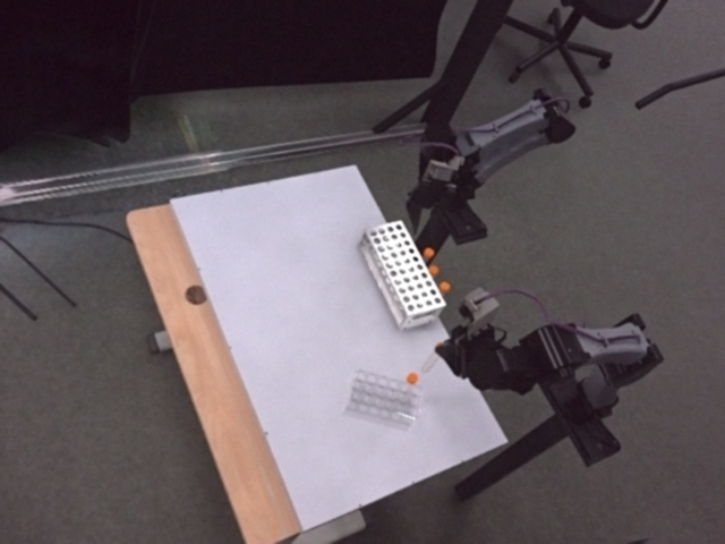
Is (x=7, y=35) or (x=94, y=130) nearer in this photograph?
(x=7, y=35)

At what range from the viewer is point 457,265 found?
262.1 cm

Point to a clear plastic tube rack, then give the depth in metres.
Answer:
[397,411], 1.415 metres

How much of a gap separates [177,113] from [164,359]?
101.6 cm

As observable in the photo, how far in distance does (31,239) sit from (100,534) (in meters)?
0.953

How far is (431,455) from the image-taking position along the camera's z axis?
1.463 metres

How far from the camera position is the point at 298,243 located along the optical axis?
166.2 cm

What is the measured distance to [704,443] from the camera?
8.185 feet

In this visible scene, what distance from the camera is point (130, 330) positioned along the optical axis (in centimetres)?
214.6

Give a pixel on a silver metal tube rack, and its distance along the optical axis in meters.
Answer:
[394, 275], 1.631 meters

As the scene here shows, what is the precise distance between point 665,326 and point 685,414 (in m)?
0.361

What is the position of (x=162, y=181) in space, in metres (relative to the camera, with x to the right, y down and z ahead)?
(-0.707, -0.318, 2.465)

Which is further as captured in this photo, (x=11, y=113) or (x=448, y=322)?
(x=448, y=322)

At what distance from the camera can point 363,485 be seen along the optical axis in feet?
4.556

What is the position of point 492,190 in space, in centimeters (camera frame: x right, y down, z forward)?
(53.5, -33.4, 287.7)

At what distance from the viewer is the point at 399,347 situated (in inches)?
62.42

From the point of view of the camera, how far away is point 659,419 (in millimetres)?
2498

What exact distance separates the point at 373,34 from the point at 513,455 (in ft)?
5.256
